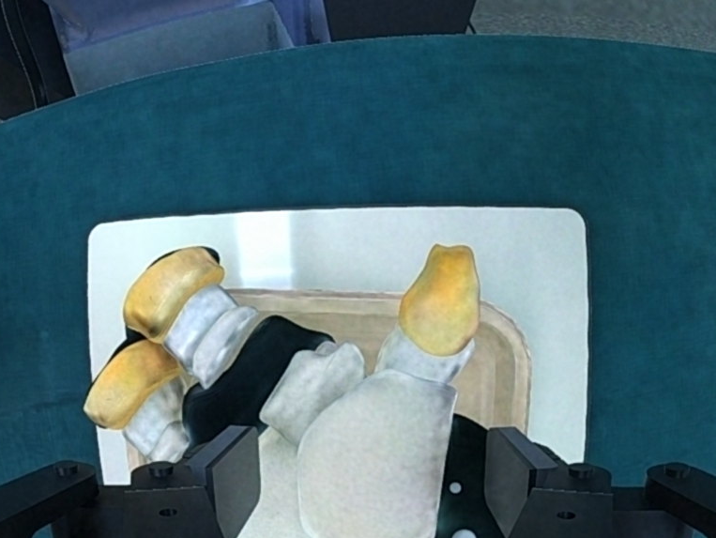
i need the depth for point column 99, row 502
[mm]
Point column 99, row 502 sits about 74 millimetres away.
What's the range from the camera to point column 422, row 502 (mm)?
Close to 118 millimetres.
What is the true 3D distance from point column 137, row 391 to point column 560, row 299 (mm)?
~214 millimetres
what is the distance from camera to point column 138, row 464 minus the distance to point column 112, row 366
[mm]
About 45 millimetres further away.
Measure how far point column 112, row 366 and point column 99, row 502 are from each other. [mm]
The distance is about 82 millimetres.
Measure the straight-line distance from point column 138, row 464 to point column 130, row 377. [mm]
About 73 millimetres, straight-line.
